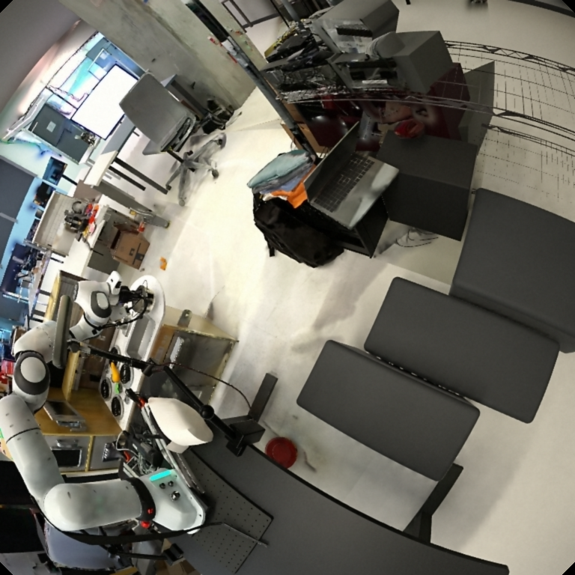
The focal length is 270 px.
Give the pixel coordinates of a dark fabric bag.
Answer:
[272,216]

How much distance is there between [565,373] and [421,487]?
0.82 m

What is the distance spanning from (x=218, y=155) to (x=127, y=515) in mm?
2568

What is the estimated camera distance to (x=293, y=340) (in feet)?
4.60

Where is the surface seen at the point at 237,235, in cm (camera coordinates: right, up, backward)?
(-33.7, 35.3, -181.4)

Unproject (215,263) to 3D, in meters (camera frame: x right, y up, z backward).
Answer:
(-0.498, 0.163, -1.841)

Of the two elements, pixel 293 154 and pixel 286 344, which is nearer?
pixel 293 154

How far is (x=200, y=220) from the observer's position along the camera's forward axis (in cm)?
207.6

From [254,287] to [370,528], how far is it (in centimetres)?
136.8

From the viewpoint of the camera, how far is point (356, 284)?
1325 mm

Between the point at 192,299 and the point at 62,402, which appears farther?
the point at 192,299

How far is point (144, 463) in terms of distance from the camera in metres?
0.71

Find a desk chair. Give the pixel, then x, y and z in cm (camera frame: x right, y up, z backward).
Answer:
(168, 128), at (-102.7, 137.7, -194.3)

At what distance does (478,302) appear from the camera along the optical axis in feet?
2.77

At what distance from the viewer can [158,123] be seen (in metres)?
1.87

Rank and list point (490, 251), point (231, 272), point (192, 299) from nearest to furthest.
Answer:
point (490, 251)
point (231, 272)
point (192, 299)

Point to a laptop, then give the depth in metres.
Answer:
(341,204), 0.964 metres

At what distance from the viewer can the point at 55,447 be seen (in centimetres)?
73.3

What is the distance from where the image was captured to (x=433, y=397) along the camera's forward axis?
696mm

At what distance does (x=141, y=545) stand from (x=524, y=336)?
2.06 meters
